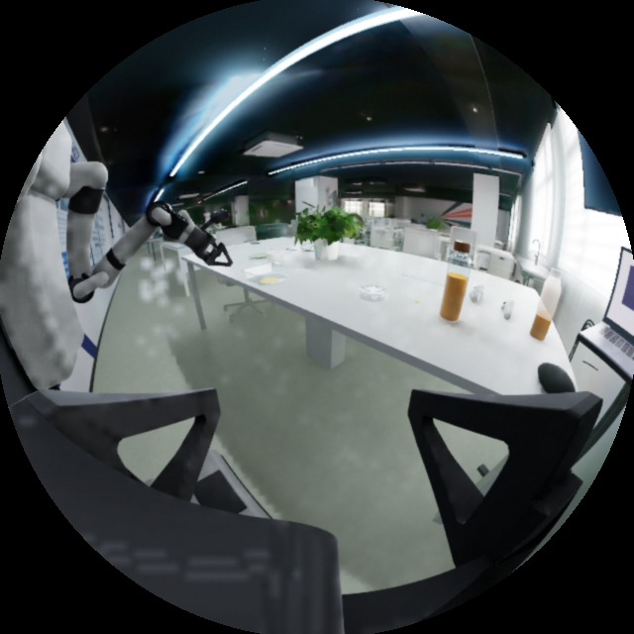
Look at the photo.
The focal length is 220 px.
20 inches: is the green plant at (326,231) farther than that from the camera?
yes

Could you check if the clear petri dish at (377,291) is closer to the camera than 10 inches?
no

Tell me which of the spot at pixel (444,345) and the spot at pixel (312,333) sits nearer to the lens.
the spot at pixel (444,345)

Give an estimate of the distance between the spot at pixel (335,254) and the clear petri dish at (377,291). No need to be exact. Don't use digits.
twenty-four inches

